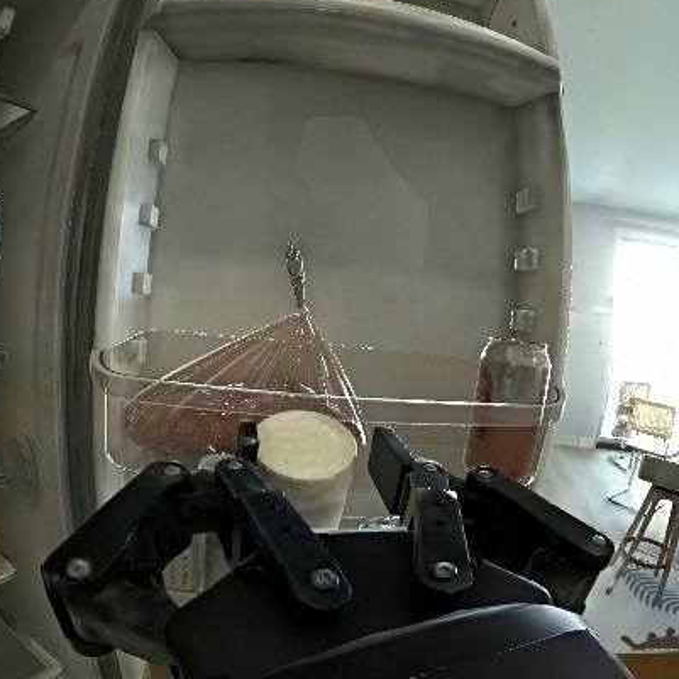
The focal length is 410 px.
Which is further into the scene, the surface at (331,290) or the surface at (141,210)? the surface at (331,290)
What is the depth value of the surface at (132,627)? No need to be exact. 2 in
distance from camera to the surface at (259,540)? No need to be exact. 3 in
How distant is the surface at (331,290) from the surface at (141,210)? No need to be exact. 7 in
